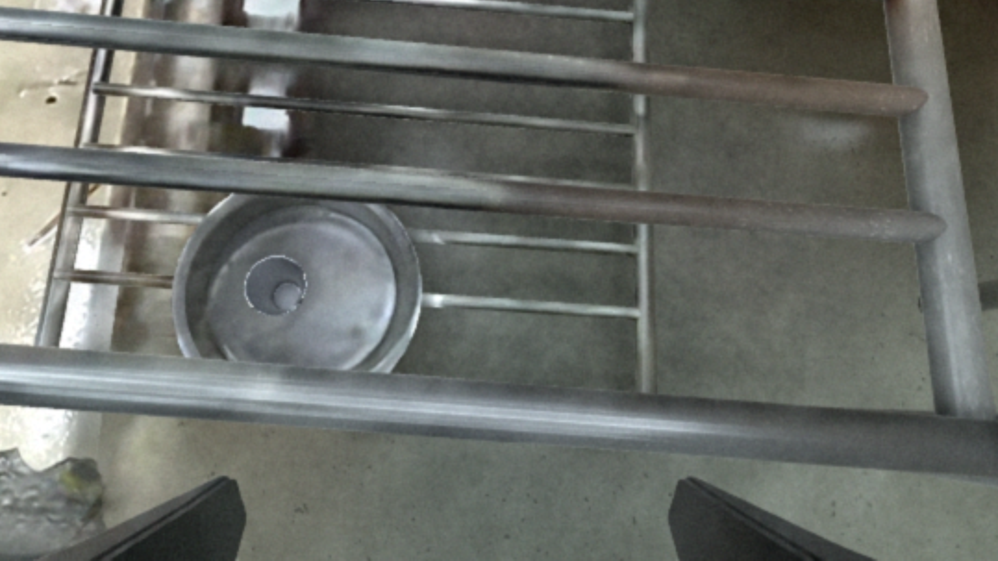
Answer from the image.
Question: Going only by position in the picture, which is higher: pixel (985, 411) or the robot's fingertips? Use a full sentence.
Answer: Pixel (985, 411) is higher in the picture.

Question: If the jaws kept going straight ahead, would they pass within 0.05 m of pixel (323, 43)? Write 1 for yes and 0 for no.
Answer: 0

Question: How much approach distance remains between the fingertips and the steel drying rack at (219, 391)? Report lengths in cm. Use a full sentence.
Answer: Along the tool axis, the steel drying rack at (219, 391) sits beyond the tool tip by 13.3 cm.

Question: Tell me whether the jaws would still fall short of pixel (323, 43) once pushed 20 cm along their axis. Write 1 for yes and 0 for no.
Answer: 1

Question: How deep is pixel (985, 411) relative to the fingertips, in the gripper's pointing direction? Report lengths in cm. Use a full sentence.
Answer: Counting only the direction the gripper points, pixel (985, 411) is ahead of the jaw tips by 15.1 cm.

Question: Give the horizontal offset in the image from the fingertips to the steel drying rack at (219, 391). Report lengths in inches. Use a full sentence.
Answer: Laterally, the steel drying rack at (219, 391) lies away from the gripper tips by 4.0 in to the left.

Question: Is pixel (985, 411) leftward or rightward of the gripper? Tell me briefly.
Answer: To reach pixel (985, 411), the hand has to go right.

